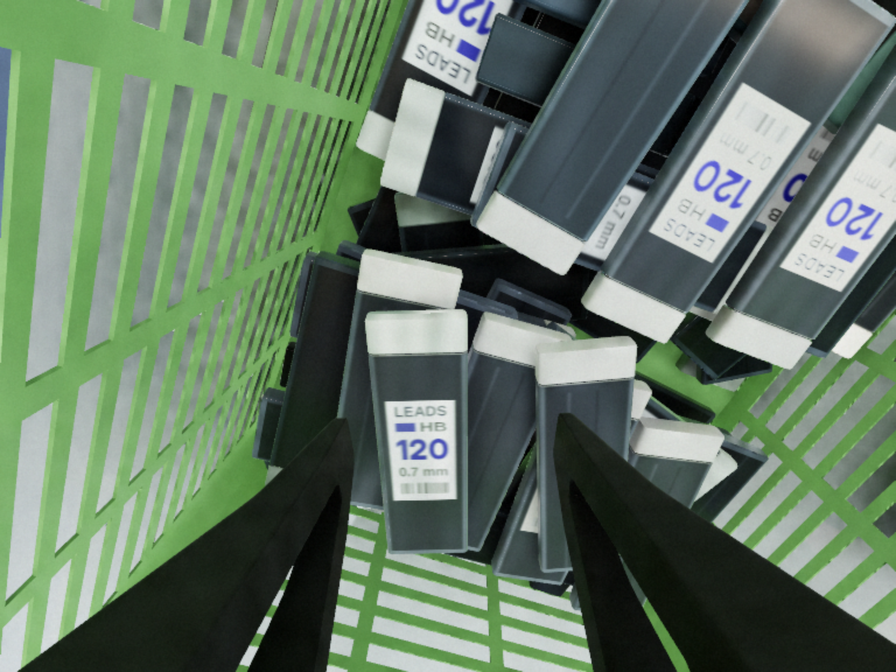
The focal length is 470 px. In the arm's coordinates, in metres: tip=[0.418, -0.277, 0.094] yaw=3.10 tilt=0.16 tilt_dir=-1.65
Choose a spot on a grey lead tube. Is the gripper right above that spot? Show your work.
Grey lead tube: pixel (407, 445)
Spot straight below the gripper: (450, 353)
Offset right in the picture: about -0.016 m
Offset up in the picture: about -0.035 m
Picture right, in the arm's axes = (cos(yaw), sin(yaw)) = (cos(3.10), sin(3.10)) = (-0.999, 0.042)
Picture up, in the arm's axes = (-sin(yaw), cos(yaw)) = (-0.042, -0.999)
Move = offset right * picture right + offset up * picture up = -0.016 * (-0.999, 0.042) + (-0.035) * (-0.042, -0.999) = (0.017, 0.034) m
New position = tip + move = (0.418, -0.277) + (0.017, 0.034) = (0.435, -0.243) m
Distance to move = sqrt(0.017^2 + 0.034^2) = 0.038 m
Lined up (within 0.02 m)? 0.038 >= 0.02, so no
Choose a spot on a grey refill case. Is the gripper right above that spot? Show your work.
Grey refill case: pixel (460, 130)
Spot straight below the gripper: (450, 353)
Offset right in the picture: about 0.005 m
Offset up in the picture: about 0.065 m
Picture right, in the arm's axes = (cos(yaw), sin(yaw)) = (cos(3.10), sin(3.10)) = (-0.999, 0.042)
Picture up, in the arm's axes = (-sin(yaw), cos(yaw)) = (-0.042, -0.999)
Move = offset right * picture right + offset up * picture up = 0.005 * (-0.999, 0.042) + 0.065 * (-0.042, -0.999) = (-0.008, -0.065) m
New position = tip + move = (0.418, -0.277) + (-0.008, -0.065) = (0.410, -0.342) m
Distance to move = sqrt((-0.008)^2 + (-0.065)^2) = 0.065 m
Lined up (within 0.02 m)? 0.065 >= 0.02, so no
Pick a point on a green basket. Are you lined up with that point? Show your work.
Green basket: pixel (236, 480)
Spot straight below the gripper: (450, 353)
Offset right in the picture: about -0.102 m
Offset up in the picture: about -0.083 m
Picture right, in the arm's axes = (cos(yaw), sin(yaw)) = (cos(3.10), sin(3.10)) = (-0.999, 0.042)
Picture up, in the arm's axes = (-sin(yaw), cos(yaw)) = (-0.042, -0.999)
Move = offset right * picture right + offset up * picture up = -0.102 * (-0.999, 0.042) + (-0.083) * (-0.042, -0.999) = (0.105, 0.079) m
New position = tip + move = (0.418, -0.277) + (0.105, 0.079) = (0.523, -0.198) m
Distance to move = sqrt(0.105^2 + 0.079^2) = 0.131 m
Lined up (within 0.02 m)? 0.131 >= 0.02, so no
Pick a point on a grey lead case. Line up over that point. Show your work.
Grey lead case: pixel (841, 216)
Spot straight below the gripper: (450, 353)
Offset right in the picture: about 0.117 m
Offset up in the picture: about 0.039 m
Picture right, in the arm's axes = (cos(yaw), sin(yaw)) = (cos(3.10), sin(3.10)) = (-0.999, 0.042)
Picture up, in the arm's axes = (-sin(yaw), cos(yaw)) = (-0.042, -0.999)
Move = offset right * picture right + offset up * picture up = 0.117 * (-0.999, 0.042) + 0.039 * (-0.042, -0.999) = (-0.119, -0.034) m
New position = tip + move = (0.418, -0.277) + (-0.119, -0.034) = (0.299, -0.311) m
Distance to move = sqrt((-0.119)^2 + (-0.034)^2) = 0.124 m
Lined up before moving (within 0.02 m)? 0.124 >= 0.02, so no
